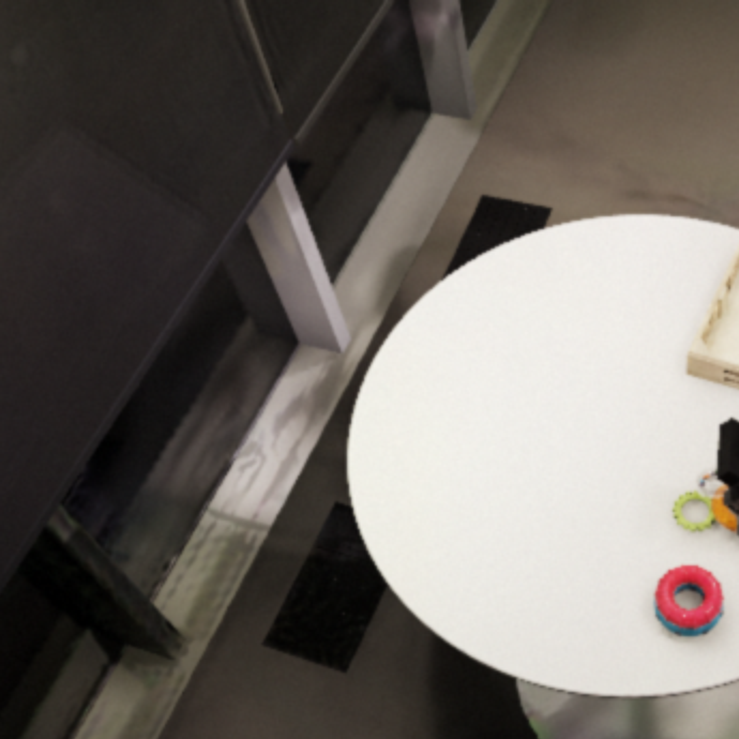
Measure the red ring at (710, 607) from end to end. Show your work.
Real size ~ 9.1 cm
Endpoints: (666, 574), (713, 621)
Size in the image = sqrt((713 - 666)**2 + (621 - 574)**2) = 66 px
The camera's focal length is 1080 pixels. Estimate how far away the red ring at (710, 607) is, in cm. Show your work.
Distance = focal length * real size / size in the image = 1080 * 9.1 / 66 = 148.9 cm
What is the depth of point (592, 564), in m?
1.604
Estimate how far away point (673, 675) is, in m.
1.495
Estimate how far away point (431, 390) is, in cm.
181.8
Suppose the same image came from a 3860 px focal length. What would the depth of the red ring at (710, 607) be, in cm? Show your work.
Distance = focal length * real size / size in the image = 3860 * 9.1 / 66 = 532.2 cm
